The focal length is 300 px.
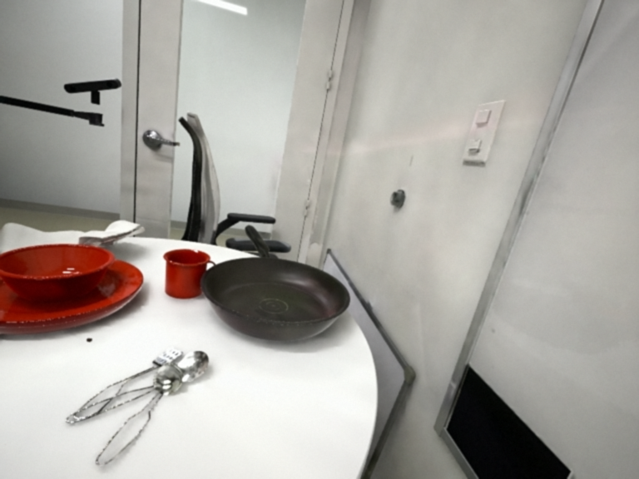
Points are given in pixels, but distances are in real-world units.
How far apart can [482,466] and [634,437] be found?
0.872 feet

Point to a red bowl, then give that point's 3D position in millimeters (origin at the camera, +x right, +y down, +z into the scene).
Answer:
[56,281], at (-420, 67, 474)

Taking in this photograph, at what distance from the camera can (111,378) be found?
0.40 m

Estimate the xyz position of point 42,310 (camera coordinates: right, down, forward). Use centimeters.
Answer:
(-44.8, 11.5, 48.0)

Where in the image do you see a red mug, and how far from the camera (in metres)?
[182,271], 0.600 metres

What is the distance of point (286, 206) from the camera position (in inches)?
68.68

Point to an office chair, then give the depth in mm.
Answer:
(205, 222), 1167 mm

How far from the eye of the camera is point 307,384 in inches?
17.96

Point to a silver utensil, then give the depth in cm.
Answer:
[161,356], 44.8 cm

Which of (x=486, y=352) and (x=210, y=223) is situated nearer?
(x=486, y=352)

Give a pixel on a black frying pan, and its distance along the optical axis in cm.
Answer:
(285, 305), 66.6 cm

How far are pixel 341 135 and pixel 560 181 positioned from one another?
136.1 centimetres

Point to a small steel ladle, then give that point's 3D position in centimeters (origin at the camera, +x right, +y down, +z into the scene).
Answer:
(172,375), at (-20.0, 18.6, 40.6)

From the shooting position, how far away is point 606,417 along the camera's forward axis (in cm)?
36.7

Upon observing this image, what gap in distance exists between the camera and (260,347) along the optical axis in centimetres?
52.1

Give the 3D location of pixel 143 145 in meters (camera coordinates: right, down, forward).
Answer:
(-0.896, -0.476, 1.513)

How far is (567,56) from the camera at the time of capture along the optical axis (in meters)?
0.48

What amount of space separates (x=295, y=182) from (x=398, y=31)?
863 millimetres

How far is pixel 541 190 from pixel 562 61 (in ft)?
0.70

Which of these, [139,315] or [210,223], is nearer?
[139,315]

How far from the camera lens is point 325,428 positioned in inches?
15.26

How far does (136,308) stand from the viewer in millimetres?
562

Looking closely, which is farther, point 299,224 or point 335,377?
point 299,224
